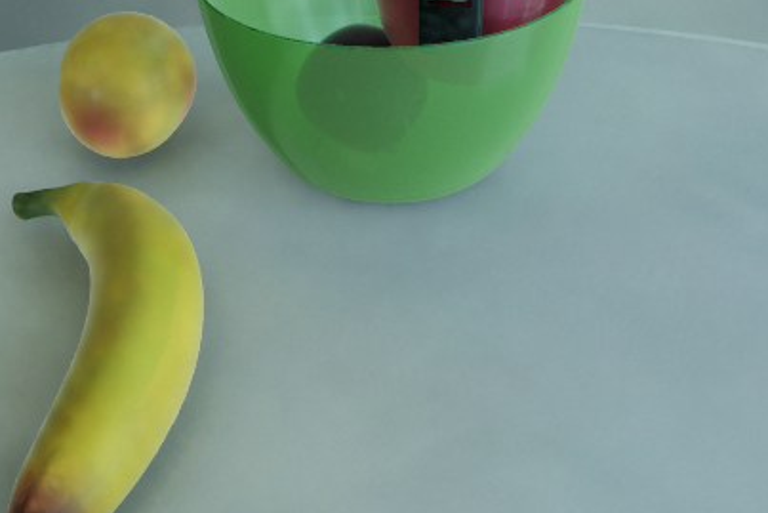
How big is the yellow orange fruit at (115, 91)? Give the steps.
Real span ≈ 5.9 cm
Endpoints: (72, 135), (175, 32)
Span in the image = sqrt((175 - 72)^2 + (135 - 32)^2) = 146 px
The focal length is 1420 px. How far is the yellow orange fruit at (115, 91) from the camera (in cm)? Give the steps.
Depth = focal length * real span / span in the image = 1420 * 5.9 / 146 = 57.4 cm
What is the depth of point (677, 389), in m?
0.455
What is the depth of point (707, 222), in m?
0.539
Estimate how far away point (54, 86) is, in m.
0.659
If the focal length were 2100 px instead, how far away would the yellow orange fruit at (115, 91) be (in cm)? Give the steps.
Depth = focal length * real span / span in the image = 2100 * 5.9 / 146 = 84.9 cm
